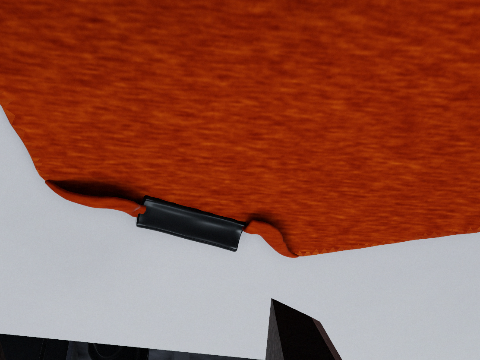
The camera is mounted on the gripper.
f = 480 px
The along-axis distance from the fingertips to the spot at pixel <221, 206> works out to 11 centimeters.
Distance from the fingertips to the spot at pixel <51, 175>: 11 centimeters.
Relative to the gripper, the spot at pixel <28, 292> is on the left.
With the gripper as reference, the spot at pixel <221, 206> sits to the right.
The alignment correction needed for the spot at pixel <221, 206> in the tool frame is 2 centimeters to the right and 3 centimeters down.
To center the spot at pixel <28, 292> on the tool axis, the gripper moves 9 centimeters to the left and 11 centimeters down.
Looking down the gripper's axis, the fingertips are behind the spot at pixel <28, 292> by 14 centimeters.
